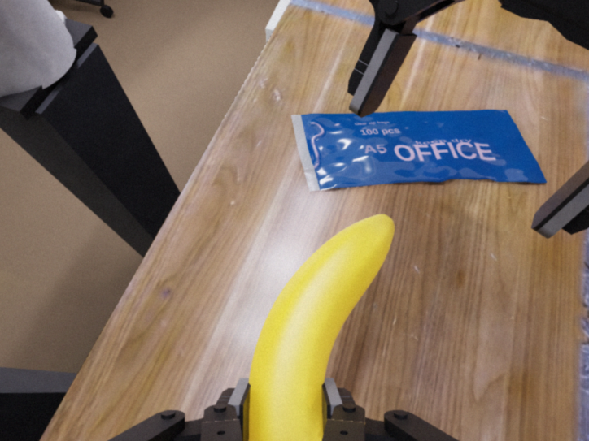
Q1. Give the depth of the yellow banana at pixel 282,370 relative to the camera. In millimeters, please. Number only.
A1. 163

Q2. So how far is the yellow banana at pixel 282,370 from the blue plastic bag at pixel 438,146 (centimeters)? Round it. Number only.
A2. 39

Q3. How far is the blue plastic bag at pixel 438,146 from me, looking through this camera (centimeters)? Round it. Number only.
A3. 46

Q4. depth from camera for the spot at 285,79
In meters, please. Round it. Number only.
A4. 0.52

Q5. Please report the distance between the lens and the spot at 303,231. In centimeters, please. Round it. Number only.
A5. 42

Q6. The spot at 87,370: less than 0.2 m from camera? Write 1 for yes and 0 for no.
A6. 0

